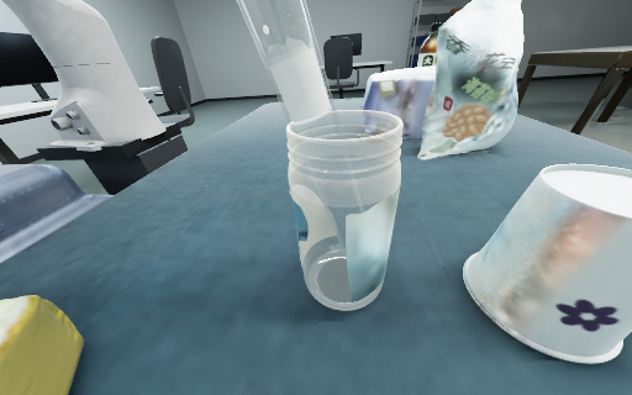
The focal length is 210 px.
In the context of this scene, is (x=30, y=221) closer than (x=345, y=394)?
No

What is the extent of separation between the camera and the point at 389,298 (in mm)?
145

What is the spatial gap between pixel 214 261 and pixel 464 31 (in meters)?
0.366

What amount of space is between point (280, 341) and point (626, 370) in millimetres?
177

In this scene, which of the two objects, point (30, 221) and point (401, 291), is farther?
point (30, 221)

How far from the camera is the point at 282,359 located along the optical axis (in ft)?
0.391

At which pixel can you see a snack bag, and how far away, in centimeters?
(468,46), 25.3 centimeters

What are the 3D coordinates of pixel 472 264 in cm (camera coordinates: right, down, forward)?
(11.2, 4.8, 15.1)

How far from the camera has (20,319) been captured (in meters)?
0.100

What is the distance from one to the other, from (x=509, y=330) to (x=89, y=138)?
2.254ft

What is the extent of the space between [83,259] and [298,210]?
0.232 m

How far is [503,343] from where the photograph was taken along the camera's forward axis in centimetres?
11.8

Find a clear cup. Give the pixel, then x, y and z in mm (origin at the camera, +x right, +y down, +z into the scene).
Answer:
(349, 251), at (16, 26, 101)

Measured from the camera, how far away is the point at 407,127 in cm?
38.3

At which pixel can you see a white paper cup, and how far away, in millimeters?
(574,231), 91 millimeters

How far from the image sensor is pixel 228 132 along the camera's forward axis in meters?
0.529

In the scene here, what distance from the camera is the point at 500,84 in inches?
10.62

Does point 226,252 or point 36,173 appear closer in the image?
point 226,252

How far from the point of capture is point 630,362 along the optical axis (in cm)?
10.8

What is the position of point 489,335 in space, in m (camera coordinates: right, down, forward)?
(0.100, 0.079, 0.122)
